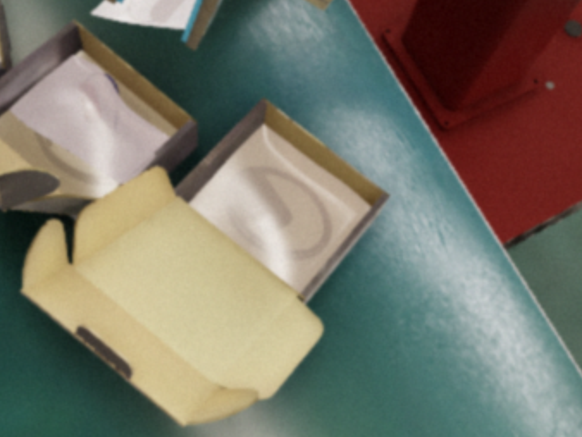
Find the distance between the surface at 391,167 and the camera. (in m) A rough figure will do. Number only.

0.53

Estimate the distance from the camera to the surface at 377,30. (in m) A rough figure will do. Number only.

1.08

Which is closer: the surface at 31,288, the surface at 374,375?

surface at 31,288

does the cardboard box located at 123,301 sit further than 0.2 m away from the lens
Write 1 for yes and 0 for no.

1

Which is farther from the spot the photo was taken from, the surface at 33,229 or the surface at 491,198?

surface at 491,198

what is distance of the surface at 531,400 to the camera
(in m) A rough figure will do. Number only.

0.48

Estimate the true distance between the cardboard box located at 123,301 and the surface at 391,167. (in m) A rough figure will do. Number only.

0.22

